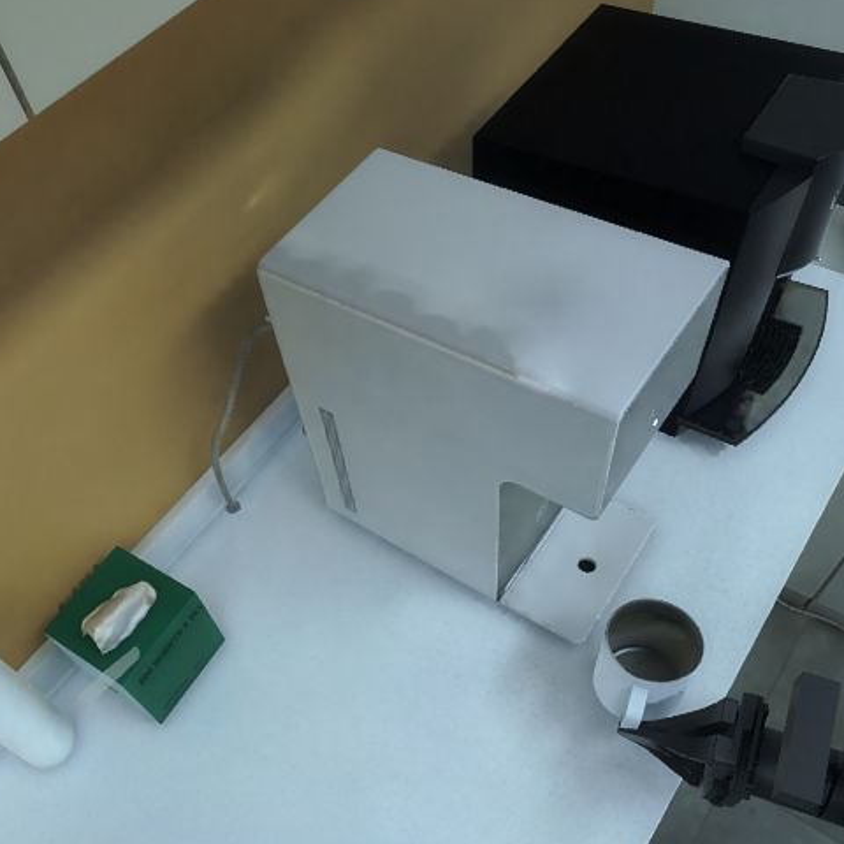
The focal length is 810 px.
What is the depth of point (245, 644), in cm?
91.2
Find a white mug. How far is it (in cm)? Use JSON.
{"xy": [649, 674], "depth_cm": 78.2}
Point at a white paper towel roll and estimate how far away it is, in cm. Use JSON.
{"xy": [20, 714], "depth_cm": 76.9}
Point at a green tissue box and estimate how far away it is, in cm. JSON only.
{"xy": [115, 625], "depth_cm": 78.1}
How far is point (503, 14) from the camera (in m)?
1.065
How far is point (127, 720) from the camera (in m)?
0.881
